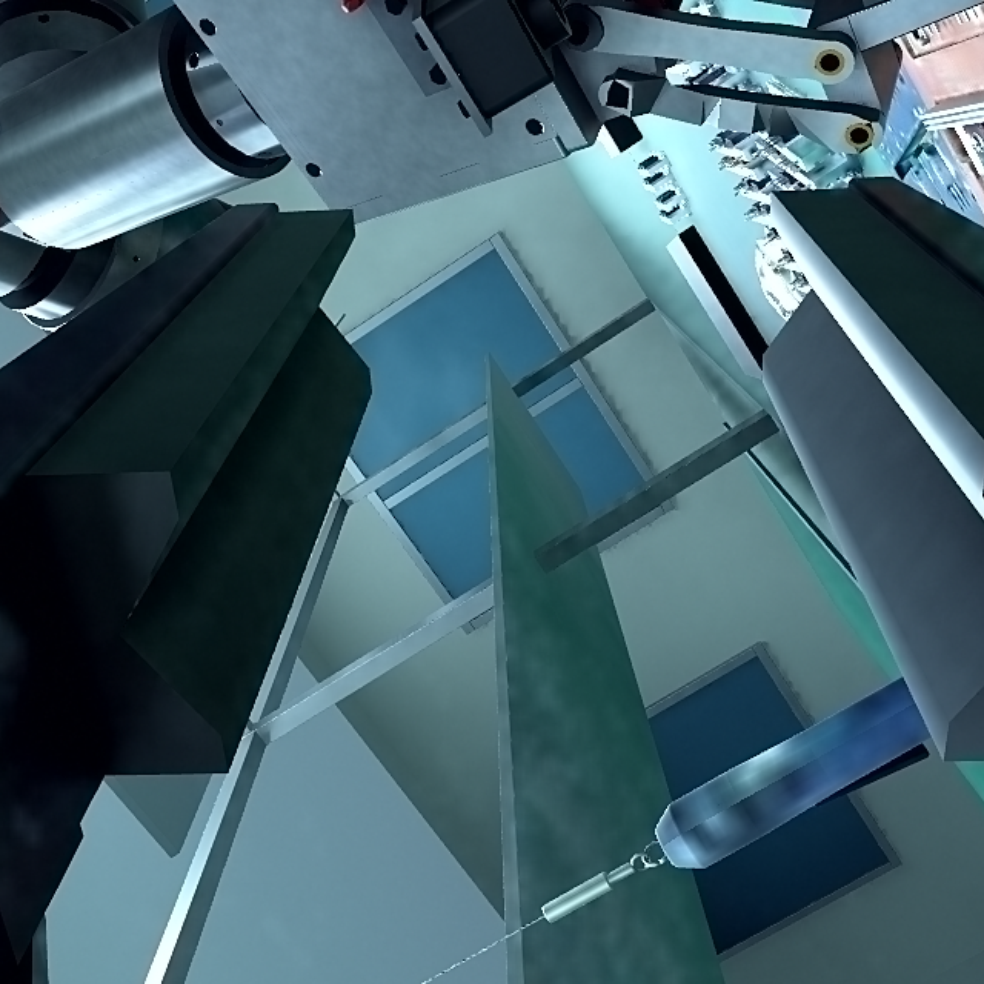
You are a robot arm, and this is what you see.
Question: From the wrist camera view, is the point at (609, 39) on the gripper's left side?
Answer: No

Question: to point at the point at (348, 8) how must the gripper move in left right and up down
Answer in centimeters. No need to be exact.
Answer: The planar move that aligns the end effector with the point at (348, 8) is 5 cm left and 2 cm up.

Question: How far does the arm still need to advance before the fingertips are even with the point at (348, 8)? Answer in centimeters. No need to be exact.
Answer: Looking down the gripper's axis, the fingertips are behind the point at (348, 8) by 16 cm.

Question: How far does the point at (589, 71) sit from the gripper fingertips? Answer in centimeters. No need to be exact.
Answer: From the end effector fingertips to the point at (589, 71) it is 17 cm.

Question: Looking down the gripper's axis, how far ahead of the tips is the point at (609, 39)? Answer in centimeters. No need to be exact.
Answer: The approach-axis offset between the TCP and the point at (609, 39) is 16 cm.

